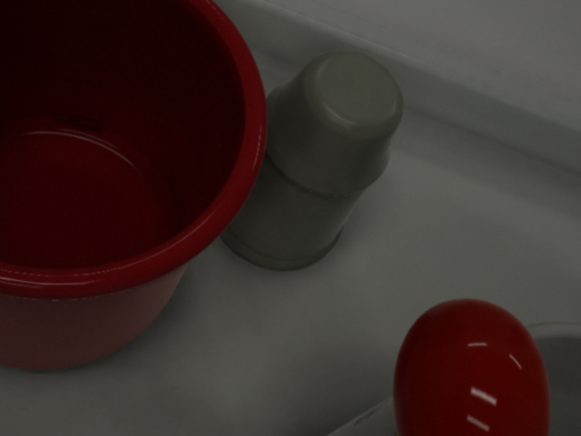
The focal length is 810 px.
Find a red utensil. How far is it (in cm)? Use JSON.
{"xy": [452, 397], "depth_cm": 6.3}
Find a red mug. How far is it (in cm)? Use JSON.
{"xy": [150, 113], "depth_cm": 23.9}
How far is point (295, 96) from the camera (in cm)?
20.9
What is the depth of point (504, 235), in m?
0.283
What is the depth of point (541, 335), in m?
0.155
